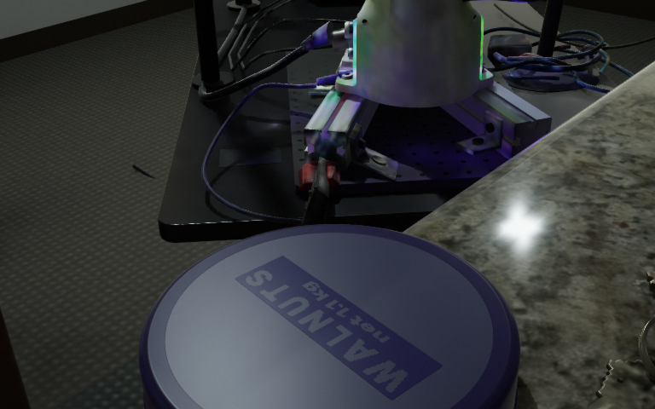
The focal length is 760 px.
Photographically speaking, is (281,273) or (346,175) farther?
(346,175)

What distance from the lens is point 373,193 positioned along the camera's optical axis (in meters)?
0.806

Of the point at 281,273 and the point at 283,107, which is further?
the point at 283,107

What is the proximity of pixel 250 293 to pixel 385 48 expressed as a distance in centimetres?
62.6

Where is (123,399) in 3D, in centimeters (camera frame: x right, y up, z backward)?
(-42.5, -40.6, -157.8)

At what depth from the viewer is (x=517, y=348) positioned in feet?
0.717

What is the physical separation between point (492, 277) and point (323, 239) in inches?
2.65

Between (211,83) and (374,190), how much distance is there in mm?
377

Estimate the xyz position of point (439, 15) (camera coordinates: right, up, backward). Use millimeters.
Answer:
(119, 200, -803)

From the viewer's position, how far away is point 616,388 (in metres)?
0.229

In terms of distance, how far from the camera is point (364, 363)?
213 millimetres

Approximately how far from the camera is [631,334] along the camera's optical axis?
0.256 m

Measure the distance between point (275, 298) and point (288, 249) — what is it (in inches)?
1.12

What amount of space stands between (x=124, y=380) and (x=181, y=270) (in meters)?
0.409

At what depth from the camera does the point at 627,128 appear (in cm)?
39.7

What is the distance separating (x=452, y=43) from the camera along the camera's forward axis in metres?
0.825

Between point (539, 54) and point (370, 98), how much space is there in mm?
375

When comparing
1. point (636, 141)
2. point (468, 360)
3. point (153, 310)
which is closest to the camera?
point (468, 360)

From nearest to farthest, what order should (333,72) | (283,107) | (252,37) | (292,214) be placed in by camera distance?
(292,214), (283,107), (333,72), (252,37)

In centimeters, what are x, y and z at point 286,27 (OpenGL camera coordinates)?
(-7.2, 30.9, -132.5)

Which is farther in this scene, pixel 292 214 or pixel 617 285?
pixel 292 214

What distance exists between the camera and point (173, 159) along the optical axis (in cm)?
88.6

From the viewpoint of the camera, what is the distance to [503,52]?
1.129 m
